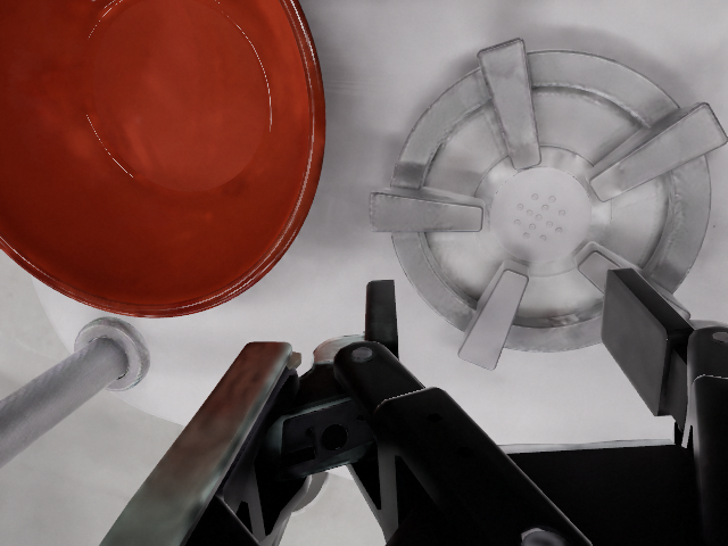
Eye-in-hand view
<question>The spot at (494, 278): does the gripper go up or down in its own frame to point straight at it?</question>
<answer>down</answer>
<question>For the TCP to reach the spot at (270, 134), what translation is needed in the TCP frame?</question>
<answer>left by 7.7 cm / up by 2.5 cm / forward by 10.4 cm</answer>
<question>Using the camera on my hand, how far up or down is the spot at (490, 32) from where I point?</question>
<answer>up by 6.5 cm</answer>
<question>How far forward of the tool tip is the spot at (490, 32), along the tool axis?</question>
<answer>11.5 cm</answer>
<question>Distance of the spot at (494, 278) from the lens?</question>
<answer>27.5 cm</answer>
